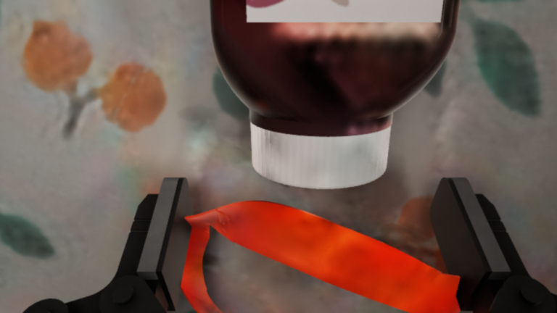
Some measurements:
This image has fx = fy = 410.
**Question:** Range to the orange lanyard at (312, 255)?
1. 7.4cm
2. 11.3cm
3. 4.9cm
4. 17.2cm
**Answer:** 2

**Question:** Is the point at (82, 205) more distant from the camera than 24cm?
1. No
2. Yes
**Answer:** 1

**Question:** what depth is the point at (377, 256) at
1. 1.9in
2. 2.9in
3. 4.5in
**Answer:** 3

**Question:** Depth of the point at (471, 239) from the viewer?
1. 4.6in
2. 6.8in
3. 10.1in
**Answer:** 1

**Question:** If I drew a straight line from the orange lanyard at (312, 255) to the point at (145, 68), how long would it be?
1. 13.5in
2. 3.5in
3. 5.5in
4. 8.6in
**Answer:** 2

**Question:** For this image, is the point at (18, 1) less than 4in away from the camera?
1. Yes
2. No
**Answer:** 2

